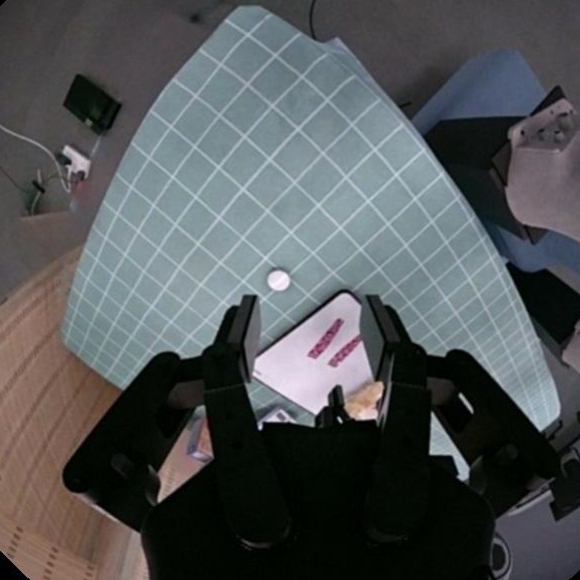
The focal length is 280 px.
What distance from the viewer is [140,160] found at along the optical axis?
0.294 meters

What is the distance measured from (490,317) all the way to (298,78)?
0.462 metres

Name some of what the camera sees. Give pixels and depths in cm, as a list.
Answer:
- power strip (67, 160): 89.4 cm
- mottled pink strip (326, 338): 40.8 cm
- black case (97, 103): 78.0 cm

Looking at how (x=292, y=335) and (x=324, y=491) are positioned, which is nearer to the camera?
(x=324, y=491)

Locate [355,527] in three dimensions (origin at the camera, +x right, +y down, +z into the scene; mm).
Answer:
(13, 49, 42)

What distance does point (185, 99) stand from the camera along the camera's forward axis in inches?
10.13

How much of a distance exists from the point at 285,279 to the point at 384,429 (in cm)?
30.6

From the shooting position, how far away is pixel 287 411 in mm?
516

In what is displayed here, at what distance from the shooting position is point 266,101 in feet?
0.853

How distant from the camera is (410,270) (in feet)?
1.168

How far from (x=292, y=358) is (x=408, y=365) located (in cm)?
36.0

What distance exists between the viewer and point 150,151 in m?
0.289

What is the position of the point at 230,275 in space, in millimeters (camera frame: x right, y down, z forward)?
(-80, -19, 371)

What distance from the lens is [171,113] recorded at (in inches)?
10.45

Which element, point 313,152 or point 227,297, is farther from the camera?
point 227,297

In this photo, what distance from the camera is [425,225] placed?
0.323 m

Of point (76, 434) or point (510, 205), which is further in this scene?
point (76, 434)

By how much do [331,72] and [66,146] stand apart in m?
1.315
